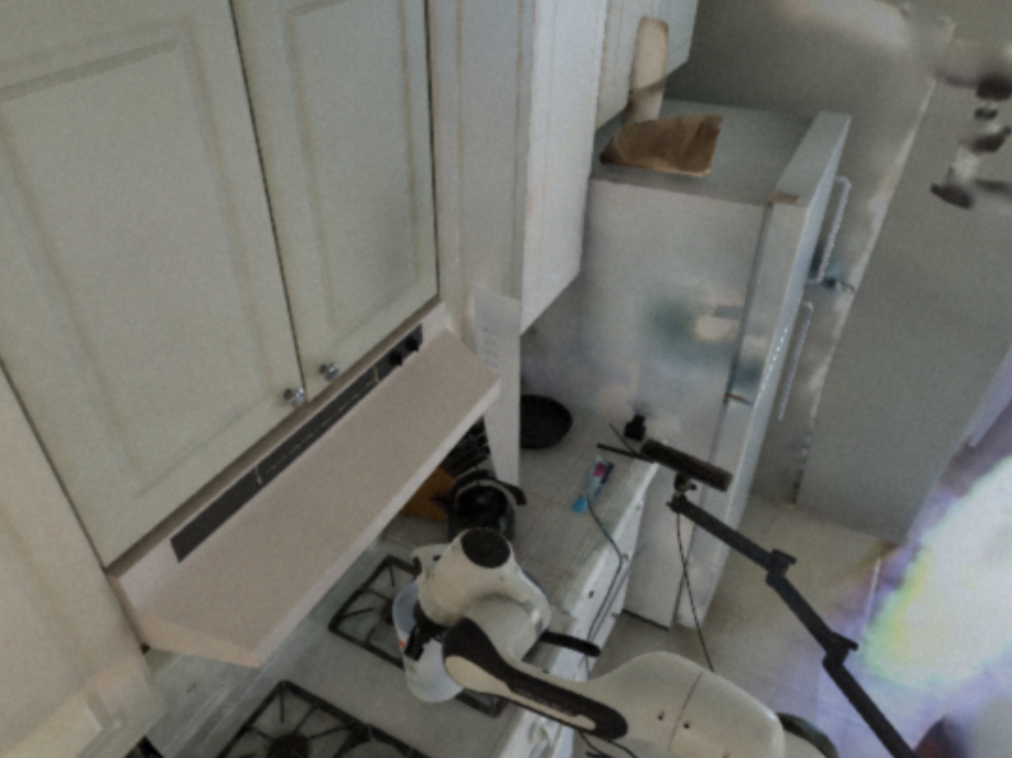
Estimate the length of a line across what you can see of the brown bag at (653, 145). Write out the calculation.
Actual size ≈ 26.5 cm
Edges: (606, 145), (714, 145)
Apparent size = 714 - 606 = 108 px
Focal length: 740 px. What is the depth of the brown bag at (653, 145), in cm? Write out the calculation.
Depth = focal length × actual size / apparent size = 740 × 26.5 / 108 = 181.6 cm
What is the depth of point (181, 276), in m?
0.844
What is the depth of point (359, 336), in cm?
119.7
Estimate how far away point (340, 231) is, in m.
1.070
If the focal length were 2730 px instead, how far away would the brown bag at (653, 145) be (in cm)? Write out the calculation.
Depth = focal length × actual size / apparent size = 2730 × 26.5 / 108 = 669.9 cm
